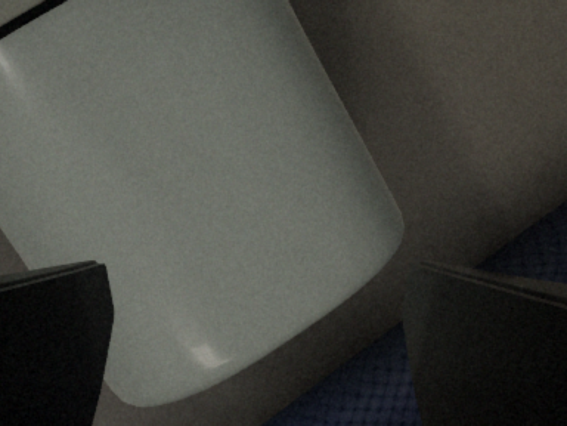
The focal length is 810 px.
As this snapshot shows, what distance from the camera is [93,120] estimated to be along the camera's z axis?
0.22 metres

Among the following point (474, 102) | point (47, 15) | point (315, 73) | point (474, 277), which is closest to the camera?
point (474, 277)

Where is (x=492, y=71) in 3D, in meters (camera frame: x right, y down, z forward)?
(0.097, -0.065, 0.379)

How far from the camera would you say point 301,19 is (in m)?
0.36

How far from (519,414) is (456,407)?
0.02 metres

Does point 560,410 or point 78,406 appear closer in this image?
point 560,410

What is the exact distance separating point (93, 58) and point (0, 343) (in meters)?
0.15

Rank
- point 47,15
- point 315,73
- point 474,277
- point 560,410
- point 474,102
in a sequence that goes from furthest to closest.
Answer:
point 474,102 → point 315,73 → point 47,15 → point 474,277 → point 560,410

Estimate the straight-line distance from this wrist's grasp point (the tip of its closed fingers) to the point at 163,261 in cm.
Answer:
10.9

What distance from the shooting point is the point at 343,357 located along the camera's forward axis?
1.213 ft

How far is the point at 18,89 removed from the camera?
21.7 cm

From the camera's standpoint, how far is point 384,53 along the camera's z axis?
369mm

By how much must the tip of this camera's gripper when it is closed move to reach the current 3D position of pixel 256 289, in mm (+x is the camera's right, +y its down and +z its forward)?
(-4, 11, 110)

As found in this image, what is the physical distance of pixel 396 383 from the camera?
0.32m

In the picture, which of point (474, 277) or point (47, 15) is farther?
point (47, 15)

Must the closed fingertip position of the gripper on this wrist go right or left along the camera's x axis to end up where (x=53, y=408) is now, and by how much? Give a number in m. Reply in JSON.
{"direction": "left", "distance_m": 0.023}

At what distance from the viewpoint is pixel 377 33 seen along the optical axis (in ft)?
1.21

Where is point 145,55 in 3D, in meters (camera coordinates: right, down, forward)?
(-0.038, -0.043, 0.223)

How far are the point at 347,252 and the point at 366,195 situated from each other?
0.02 m

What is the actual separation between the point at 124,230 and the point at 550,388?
0.17m

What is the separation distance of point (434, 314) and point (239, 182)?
0.13m

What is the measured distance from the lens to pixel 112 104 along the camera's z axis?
0.726 feet

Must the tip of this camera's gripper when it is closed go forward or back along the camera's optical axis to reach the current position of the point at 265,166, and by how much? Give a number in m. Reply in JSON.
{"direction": "forward", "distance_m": 0.110}

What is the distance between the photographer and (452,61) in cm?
37.5

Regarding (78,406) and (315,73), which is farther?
(315,73)

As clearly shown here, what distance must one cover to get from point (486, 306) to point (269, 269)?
0.15 metres

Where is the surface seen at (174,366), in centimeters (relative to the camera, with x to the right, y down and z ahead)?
(-3.1, 4.4, 23.5)
